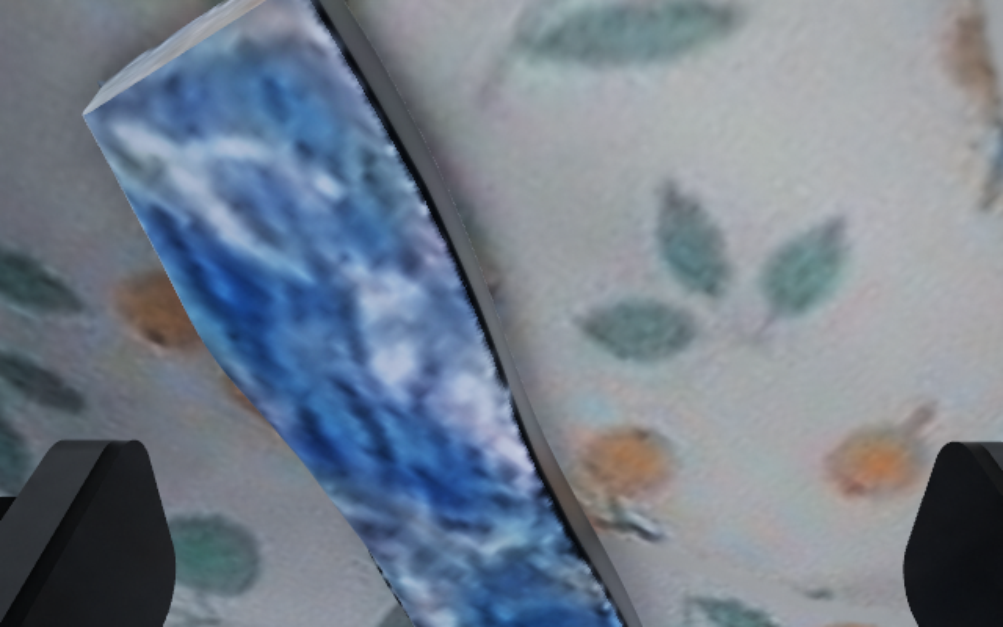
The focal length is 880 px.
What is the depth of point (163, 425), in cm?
21.0
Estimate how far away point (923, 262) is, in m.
0.187
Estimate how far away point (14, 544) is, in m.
0.071
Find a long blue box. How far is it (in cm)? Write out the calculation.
Position in the image: (372, 323)
Opposite edges: (255, 407), (487, 284)
Span in the image = √((487 − 255)² + (407 − 284)²) = 263 px
Actual span ≈ 5.4 cm
Depth = focal length × actual span / span in the image = 880 × 5.4 / 263 = 18.1 cm
